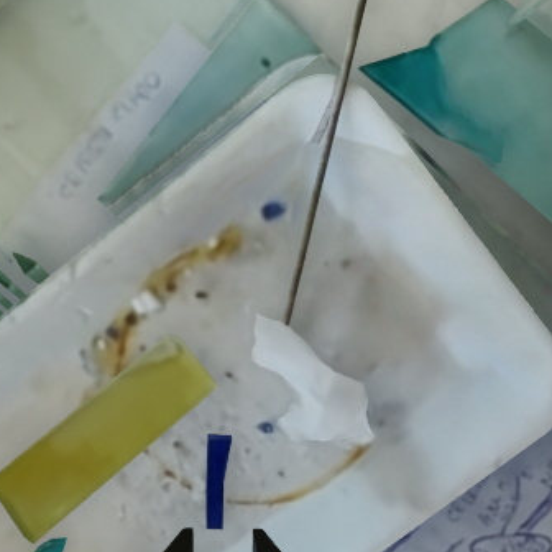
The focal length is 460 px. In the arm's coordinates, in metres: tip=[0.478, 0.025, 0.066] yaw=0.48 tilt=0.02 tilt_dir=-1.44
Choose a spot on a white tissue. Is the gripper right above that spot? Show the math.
White tissue: at (283, 354)
Spot straight below the gripper: (224, 468)
Offset right in the picture ≈ 0.023 m
Offset up in the picture ≈ 0.046 m
Picture right, in the arm's axes = (cos(yaw), sin(yaw)) = (cos(0.48), sin(0.48)) = (0.887, 0.462)
Picture up, in the arm's axes = (-sin(yaw), cos(yaw)) = (-0.462, 0.887)
Move = offset right · picture right + offset up · picture up = 0.023 · (0.887, 0.462) + 0.046 · (-0.462, 0.887) = (-0.001, 0.051) m
New position = tip + move = (0.478, 0.025) + (-0.001, 0.051) = (0.477, 0.076) m
Distance to move = √((-0.001)² + 0.051²) = 0.051 m
Lined up (within 0.02 m)? 0.051 ≥ 0.02, so no
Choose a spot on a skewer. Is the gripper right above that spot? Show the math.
Skewer: at (291, 303)
Spot straight below the gripper: (224, 468)
Offset right in the picture ≈ 0.025 m
Offset up in the picture ≈ 0.065 m
Picture right, in the arm's axes = (cos(yaw), sin(yaw)) = (cos(0.48), sin(0.48)) = (0.887, 0.462)
Picture up, in the arm's axes = (-sin(yaw), cos(yaw)) = (-0.462, 0.887)
Move = offset right · picture right + offset up · picture up = 0.025 · (0.887, 0.462) + 0.065 · (-0.462, 0.887) = (-0.008, 0.069) m
New position = tip + move = (0.478, 0.025) + (-0.008, 0.069) = (0.470, 0.094) m
Distance to move = √((-0.008)² + 0.069²) = 0.069 m
Lined up (within 0.02 m)? 0.069 ≥ 0.02, so no
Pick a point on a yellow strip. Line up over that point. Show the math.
Yellow strip: at (176, 380)
Spot straight below the gripper: (224, 468)
Offset right in the picture ≈ -0.017 m
Offset up in the picture ≈ 0.036 m
Picture right, in the arm's axes = (cos(yaw), sin(yaw)) = (cos(0.48), sin(0.48)) = (0.887, 0.462)
Picture up, in the arm's axes = (-sin(yaw), cos(yaw)) = (-0.462, 0.887)
Move = offset right · picture right + offset up · picture up = -0.017 · (0.887, 0.462) + 0.036 · (-0.462, 0.887) = (-0.032, 0.024) m
New position = tip + move = (0.478, 0.025) + (-0.032, 0.024) = (0.446, 0.049) m
Distance to move = √((-0.032)² + 0.024²) = 0.040 m
Lined up to begin with (within 0.02 m)? 0.040 ≥ 0.02, so no
